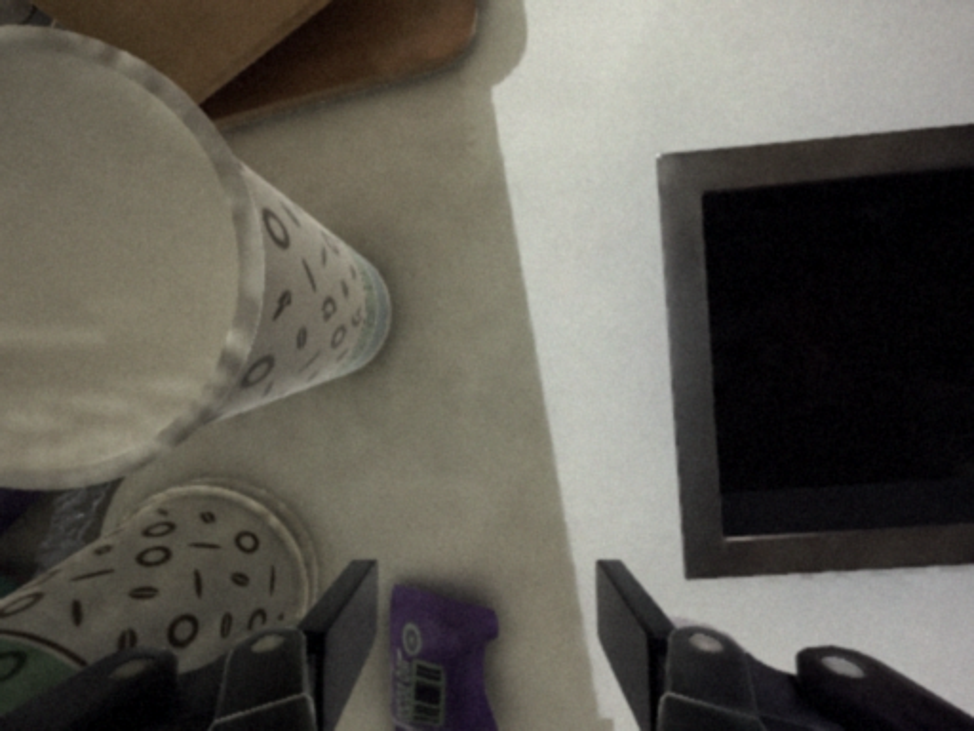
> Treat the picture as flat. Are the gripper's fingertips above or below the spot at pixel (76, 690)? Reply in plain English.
The gripper's fingertips appear above the spot at pixel (76, 690) in the picture.
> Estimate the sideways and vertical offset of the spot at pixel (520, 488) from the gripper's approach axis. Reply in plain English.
To line the gripper up with the spot at pixel (520, 488) in its own frame, it should move 1.5 cm right and 1.4 cm up.
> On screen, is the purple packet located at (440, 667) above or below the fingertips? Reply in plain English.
In the photo, the purple packet located at (440, 667) is below the fingertips.
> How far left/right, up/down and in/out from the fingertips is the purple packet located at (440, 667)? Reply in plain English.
The move is 1.9 cm left, 5.5 cm down and 5.2 cm forward.
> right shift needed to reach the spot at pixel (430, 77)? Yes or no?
no
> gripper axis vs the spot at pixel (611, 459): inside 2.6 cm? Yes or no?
no
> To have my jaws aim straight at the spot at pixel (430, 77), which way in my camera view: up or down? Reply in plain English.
Up, in its own frame.
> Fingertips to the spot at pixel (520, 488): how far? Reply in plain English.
That's about 6.6 cm.
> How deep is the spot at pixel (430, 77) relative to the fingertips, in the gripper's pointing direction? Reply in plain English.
Around 4.1 cm forward.
